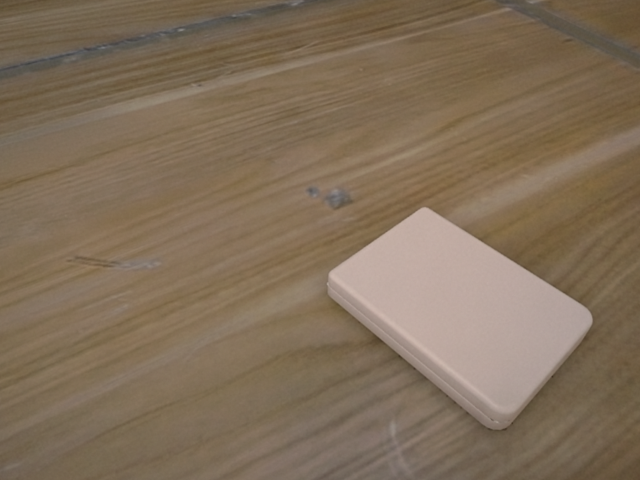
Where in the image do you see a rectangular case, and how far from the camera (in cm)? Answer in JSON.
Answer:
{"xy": [470, 347], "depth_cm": 18.5}

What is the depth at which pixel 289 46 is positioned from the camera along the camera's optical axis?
0.38m

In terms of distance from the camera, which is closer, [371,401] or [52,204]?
[371,401]

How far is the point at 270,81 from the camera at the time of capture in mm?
344

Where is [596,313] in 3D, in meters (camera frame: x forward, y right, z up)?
(0.215, 0.112, -0.030)

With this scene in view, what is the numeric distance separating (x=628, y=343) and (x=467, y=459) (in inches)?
3.32

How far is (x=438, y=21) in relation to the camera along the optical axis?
416 mm

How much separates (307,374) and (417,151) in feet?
0.50

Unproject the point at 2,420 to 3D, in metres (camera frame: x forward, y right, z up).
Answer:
(0.178, -0.106, -0.060)

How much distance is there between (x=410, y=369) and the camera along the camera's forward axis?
7.67 inches

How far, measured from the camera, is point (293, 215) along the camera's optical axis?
25.3cm

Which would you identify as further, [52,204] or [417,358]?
[52,204]

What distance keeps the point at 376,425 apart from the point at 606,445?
76 millimetres

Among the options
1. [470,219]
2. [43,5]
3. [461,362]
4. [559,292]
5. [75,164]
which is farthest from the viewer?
[43,5]

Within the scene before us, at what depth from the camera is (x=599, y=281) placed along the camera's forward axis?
0.23m

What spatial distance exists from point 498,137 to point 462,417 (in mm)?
178

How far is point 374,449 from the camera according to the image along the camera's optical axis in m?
0.17

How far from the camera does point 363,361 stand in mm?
197
